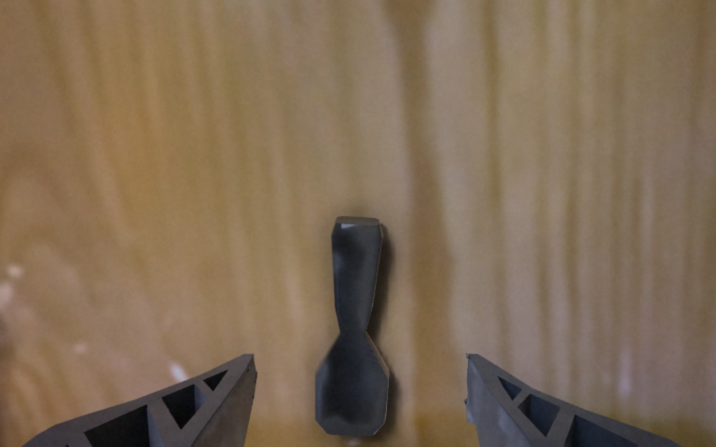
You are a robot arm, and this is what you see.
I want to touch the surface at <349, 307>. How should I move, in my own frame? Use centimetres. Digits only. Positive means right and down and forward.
[-0.2, -0.6, 2.5]
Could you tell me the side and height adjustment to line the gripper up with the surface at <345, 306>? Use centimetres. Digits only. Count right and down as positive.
[-0.3, -0.6]
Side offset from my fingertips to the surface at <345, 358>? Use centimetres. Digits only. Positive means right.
-0.3
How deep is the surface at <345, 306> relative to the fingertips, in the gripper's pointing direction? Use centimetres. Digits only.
2.5
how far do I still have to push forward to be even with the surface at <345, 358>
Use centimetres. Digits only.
2.6
